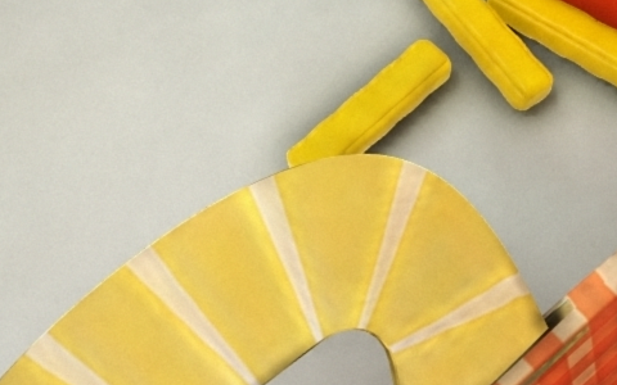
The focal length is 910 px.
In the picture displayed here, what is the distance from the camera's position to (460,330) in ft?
0.407

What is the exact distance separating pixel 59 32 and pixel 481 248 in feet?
0.607

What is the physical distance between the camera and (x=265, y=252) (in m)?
0.120

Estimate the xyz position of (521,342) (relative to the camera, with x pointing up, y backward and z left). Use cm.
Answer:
(-2.1, -12.6, -3.0)

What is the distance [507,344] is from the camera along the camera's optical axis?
0.411 feet

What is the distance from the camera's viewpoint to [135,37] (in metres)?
0.270

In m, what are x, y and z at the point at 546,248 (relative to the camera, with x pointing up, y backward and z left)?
(-0.015, -0.234, -0.062)

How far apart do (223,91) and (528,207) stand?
92 mm

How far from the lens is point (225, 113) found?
0.847 ft

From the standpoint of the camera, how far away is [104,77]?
10.48 inches

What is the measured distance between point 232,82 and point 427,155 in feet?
0.197

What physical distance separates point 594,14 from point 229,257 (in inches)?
6.64

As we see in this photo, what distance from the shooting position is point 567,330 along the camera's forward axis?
12.8cm

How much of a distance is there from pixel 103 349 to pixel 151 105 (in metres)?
0.153

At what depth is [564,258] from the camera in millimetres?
233

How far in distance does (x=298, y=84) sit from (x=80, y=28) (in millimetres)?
68

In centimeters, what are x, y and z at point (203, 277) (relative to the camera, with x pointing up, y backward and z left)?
(-1.1, -11.8, 1.3)

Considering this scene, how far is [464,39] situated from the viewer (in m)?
0.250
